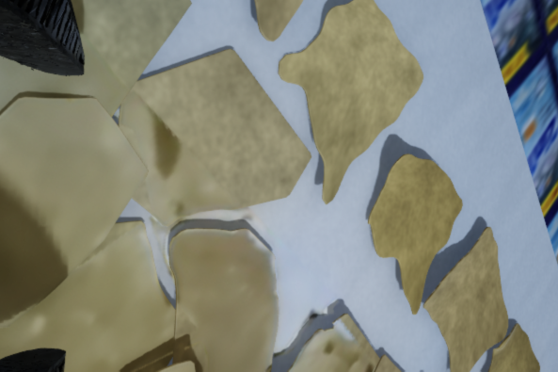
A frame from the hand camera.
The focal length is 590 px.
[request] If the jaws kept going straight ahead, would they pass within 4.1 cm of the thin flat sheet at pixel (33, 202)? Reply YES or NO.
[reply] YES
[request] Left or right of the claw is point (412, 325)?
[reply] right
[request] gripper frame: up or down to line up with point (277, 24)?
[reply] up
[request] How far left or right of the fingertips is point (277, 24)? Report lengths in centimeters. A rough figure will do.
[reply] 5 cm right
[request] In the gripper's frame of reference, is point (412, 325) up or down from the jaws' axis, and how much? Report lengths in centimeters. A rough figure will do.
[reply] 7 cm down
